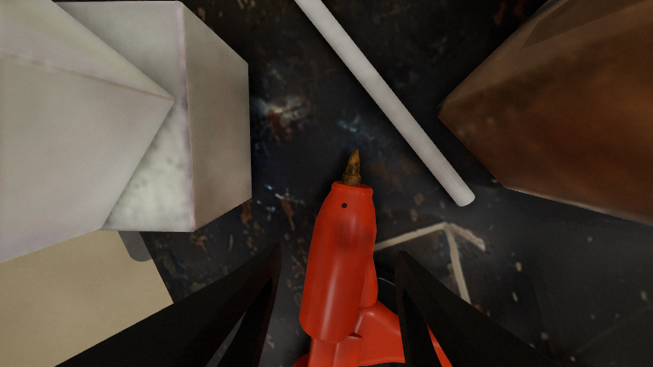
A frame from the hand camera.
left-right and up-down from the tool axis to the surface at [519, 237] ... 0.108 m to the right and 0.020 m down.
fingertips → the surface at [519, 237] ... 0.118 m.
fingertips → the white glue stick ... 0.092 m.
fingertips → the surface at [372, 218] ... 0.034 m.
